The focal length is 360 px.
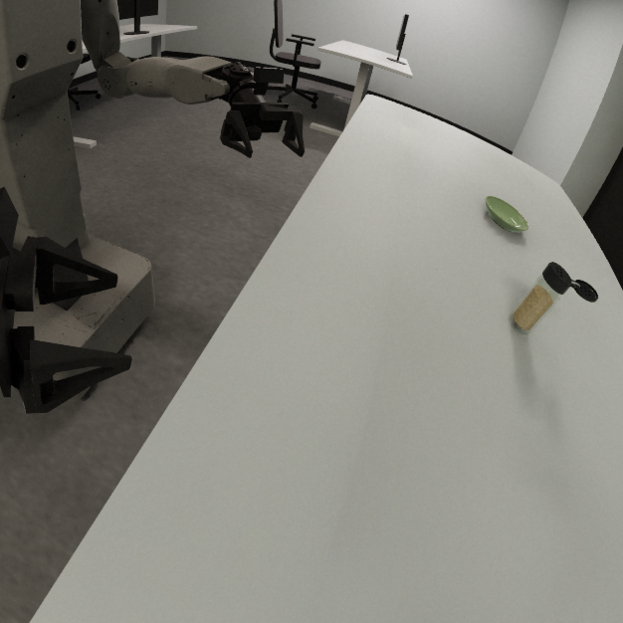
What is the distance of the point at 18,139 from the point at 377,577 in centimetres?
83.4

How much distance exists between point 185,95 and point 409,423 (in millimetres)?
704

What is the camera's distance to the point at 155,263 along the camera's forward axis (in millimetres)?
1391

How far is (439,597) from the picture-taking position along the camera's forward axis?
19.9 cm

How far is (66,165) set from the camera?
2.047 feet

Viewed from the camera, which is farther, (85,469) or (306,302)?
(85,469)

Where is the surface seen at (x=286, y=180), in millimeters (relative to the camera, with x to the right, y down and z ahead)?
(-135, -796, 2087)

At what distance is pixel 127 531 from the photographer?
0.178 meters

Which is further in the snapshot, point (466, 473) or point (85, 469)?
point (85, 469)

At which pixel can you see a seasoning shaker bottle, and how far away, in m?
(533, 303), 0.376 m

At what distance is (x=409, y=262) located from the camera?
43.8 centimetres

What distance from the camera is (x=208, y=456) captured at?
0.751ft

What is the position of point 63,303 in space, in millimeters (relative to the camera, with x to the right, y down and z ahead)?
(-695, -21, 837)

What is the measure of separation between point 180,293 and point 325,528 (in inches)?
48.98

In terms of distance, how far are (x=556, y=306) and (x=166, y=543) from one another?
589 millimetres

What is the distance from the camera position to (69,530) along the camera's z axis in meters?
0.684

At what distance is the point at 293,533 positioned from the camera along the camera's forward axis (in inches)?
8.27
